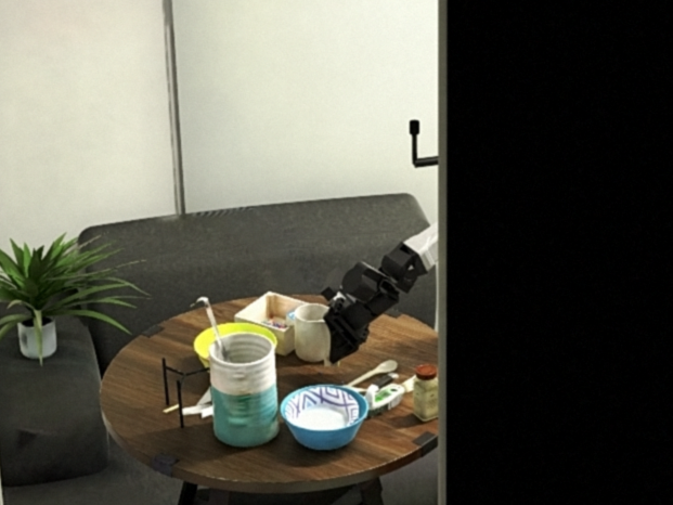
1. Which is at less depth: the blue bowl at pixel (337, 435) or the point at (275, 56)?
the blue bowl at pixel (337, 435)
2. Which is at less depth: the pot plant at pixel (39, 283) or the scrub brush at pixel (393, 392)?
the scrub brush
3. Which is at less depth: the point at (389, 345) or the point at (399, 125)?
the point at (389, 345)
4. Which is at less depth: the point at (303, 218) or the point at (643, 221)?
the point at (643, 221)
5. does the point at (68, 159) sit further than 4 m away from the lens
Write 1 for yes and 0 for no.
1
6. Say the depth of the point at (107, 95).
5.72 m
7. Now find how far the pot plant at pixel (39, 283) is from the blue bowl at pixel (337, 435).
1.47 m
